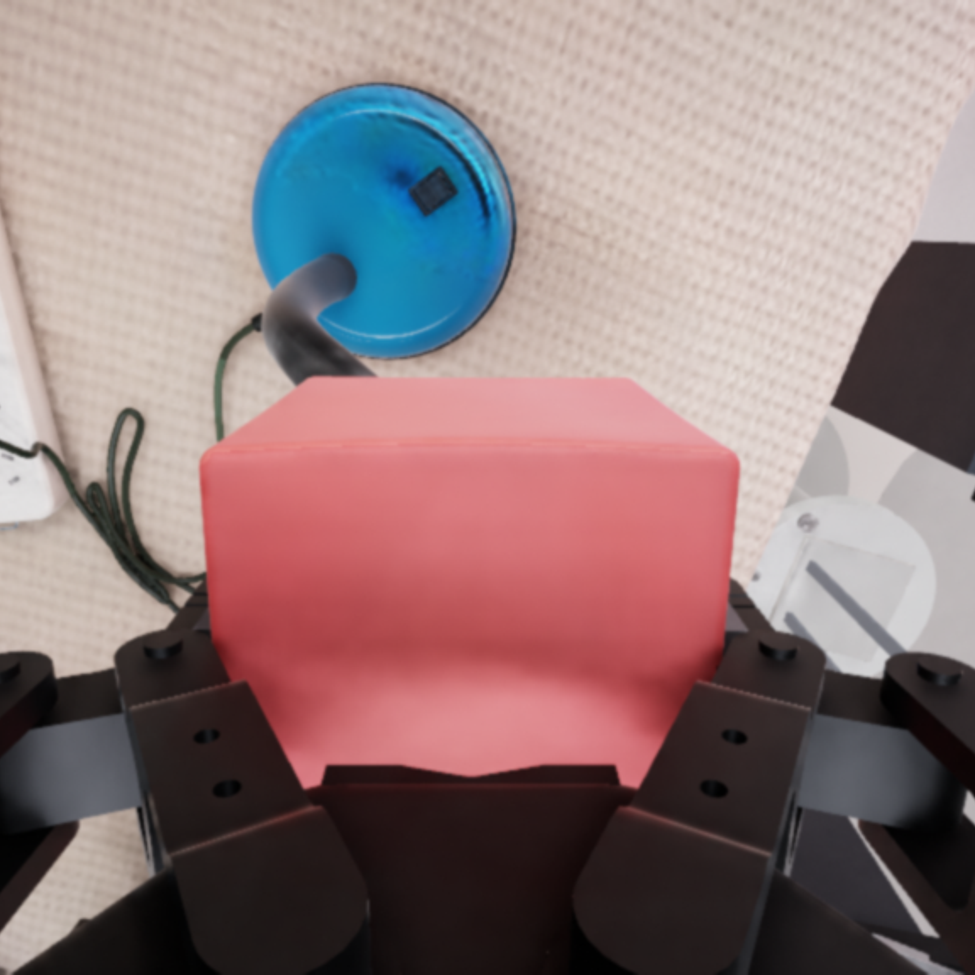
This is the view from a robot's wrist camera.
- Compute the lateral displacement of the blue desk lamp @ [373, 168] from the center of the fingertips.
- To be in line with the blue desk lamp @ [373, 168], the fingertips should slide 51 mm left.
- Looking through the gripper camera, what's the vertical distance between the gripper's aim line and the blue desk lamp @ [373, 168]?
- For the arm to point straight at the blue desk lamp @ [373, 168], its up/down shift in the gripper's own frame is 94 mm up.
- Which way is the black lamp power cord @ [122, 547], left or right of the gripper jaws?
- With respect to the fingers, the black lamp power cord @ [122, 547] is located on the left.
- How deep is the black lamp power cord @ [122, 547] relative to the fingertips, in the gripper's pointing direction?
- In the pointing direction, the distance still to close between the jaws and the black lamp power cord @ [122, 547] is 325 mm.
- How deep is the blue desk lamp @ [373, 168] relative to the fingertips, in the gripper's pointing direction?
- Counting only the direction the gripper points, the blue desk lamp @ [373, 168] is ahead of the jaw tips by 315 mm.
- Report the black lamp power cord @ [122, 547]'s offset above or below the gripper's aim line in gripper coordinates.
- The up/down move of the end effector in its own frame that lines it up with the black lamp power cord @ [122, 547] is 119 mm down.
